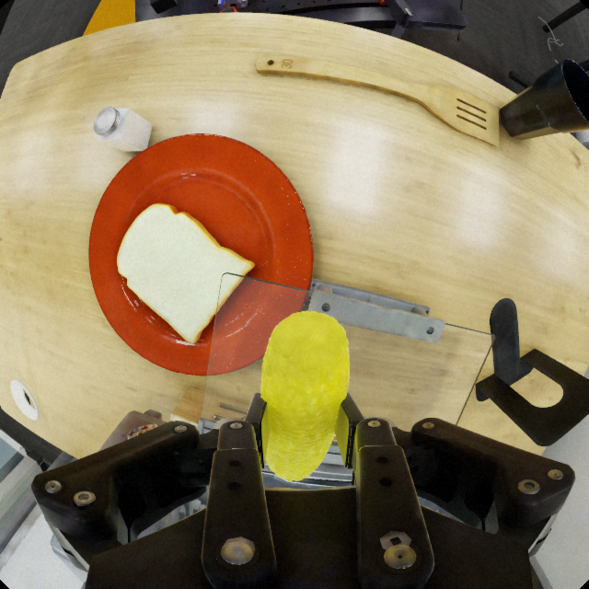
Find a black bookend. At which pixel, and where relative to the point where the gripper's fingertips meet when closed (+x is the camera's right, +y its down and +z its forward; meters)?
(539, 429), offset (0.255, 0.085, 0.061)

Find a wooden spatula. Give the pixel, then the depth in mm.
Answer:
(455, 113), 242 mm

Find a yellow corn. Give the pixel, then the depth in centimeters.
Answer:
(294, 383), 9.9 centimeters

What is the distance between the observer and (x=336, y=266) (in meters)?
0.290

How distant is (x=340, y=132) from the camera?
0.259 m

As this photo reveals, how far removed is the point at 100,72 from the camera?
0.769ft

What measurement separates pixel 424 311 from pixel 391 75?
0.269 metres

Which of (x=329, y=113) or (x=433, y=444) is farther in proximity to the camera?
(x=329, y=113)

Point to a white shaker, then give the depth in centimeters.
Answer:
(137, 136), 23.7 centimeters

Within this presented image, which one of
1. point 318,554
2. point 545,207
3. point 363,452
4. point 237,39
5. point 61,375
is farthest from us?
point 61,375

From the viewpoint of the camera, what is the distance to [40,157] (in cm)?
25.8

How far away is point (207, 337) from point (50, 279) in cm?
26.2

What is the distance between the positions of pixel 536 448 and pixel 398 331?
492 mm

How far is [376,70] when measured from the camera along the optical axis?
0.788 ft

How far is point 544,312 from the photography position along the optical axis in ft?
0.974

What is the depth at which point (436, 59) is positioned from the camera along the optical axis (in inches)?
9.10

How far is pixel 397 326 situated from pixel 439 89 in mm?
274

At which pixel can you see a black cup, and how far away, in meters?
[530, 114], 0.189 meters

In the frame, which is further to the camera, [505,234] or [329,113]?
[505,234]

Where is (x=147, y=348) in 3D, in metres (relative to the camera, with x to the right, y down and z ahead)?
(-0.168, 0.062, 0.291)

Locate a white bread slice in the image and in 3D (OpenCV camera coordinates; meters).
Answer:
(172, 257), at (-0.123, -0.038, 0.266)

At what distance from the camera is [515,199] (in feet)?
0.874

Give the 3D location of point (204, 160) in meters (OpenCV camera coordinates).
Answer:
(-0.090, -0.134, 0.252)
